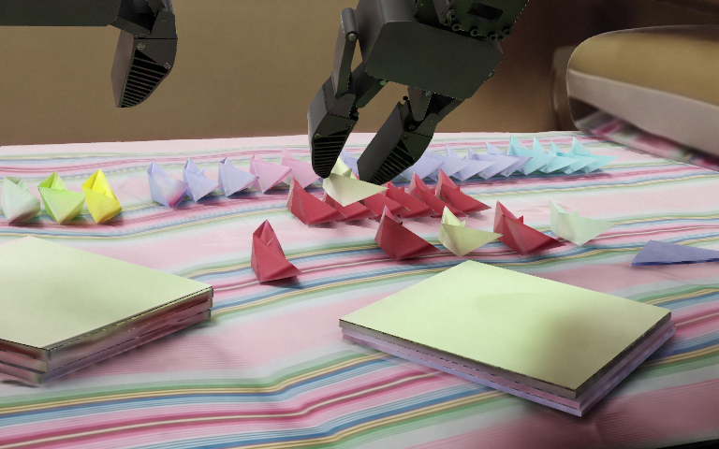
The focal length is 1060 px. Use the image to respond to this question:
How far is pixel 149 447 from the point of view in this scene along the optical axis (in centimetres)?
46.3

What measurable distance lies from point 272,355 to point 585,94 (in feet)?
2.50

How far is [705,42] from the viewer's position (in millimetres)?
1105

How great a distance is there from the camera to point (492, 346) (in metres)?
0.57

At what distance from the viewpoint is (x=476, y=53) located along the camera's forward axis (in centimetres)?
63.5

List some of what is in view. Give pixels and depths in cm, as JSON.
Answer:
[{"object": "lavender paper boat", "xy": [161, 189], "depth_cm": 85.0}, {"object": "pale green paper boat", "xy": [339, 183], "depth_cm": 71.8}, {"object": "purple folded paper", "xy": [691, 253], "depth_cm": 76.8}]

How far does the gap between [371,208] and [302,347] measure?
10.42 inches

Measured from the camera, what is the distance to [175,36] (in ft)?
1.75

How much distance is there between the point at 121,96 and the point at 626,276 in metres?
0.36

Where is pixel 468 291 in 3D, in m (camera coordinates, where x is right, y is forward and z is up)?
(0.067, 0.645, -0.041)

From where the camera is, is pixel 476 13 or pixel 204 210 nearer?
pixel 476 13

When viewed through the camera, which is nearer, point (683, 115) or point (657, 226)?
point (657, 226)

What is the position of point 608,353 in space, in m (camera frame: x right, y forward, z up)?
(0.133, 0.564, -0.069)

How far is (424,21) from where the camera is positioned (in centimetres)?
61.4

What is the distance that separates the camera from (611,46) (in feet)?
3.95

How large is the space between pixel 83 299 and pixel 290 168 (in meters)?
0.33

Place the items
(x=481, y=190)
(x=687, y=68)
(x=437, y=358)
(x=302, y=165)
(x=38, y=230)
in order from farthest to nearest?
1. (x=687, y=68)
2. (x=481, y=190)
3. (x=302, y=165)
4. (x=38, y=230)
5. (x=437, y=358)

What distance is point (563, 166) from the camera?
3.346 feet
